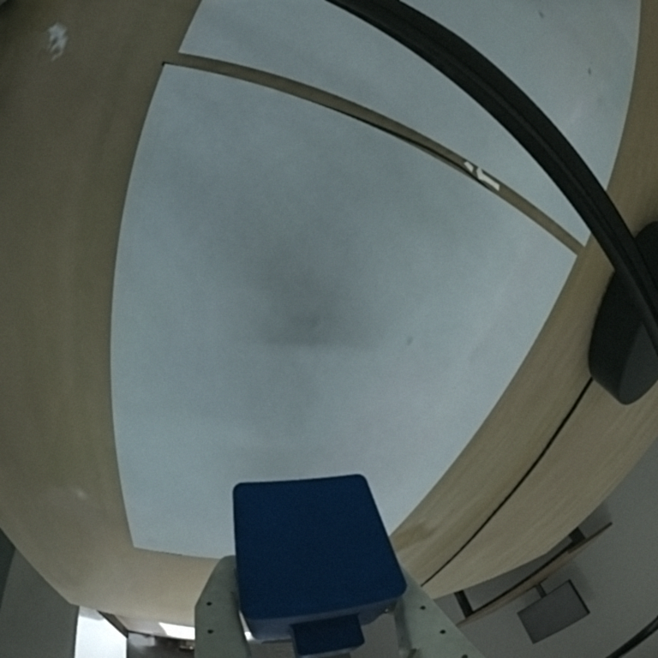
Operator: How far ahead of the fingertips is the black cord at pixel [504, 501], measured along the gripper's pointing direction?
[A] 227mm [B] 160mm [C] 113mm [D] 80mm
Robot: B
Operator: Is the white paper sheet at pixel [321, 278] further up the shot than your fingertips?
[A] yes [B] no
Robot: A
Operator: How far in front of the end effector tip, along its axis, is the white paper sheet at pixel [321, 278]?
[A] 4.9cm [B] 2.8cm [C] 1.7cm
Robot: A
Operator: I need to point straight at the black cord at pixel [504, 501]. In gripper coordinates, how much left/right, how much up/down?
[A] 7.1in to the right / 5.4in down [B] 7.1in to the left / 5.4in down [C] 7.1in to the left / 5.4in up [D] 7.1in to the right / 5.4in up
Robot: A
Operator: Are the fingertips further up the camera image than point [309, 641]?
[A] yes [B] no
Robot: A
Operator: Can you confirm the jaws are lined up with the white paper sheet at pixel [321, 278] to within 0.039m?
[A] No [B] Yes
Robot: A
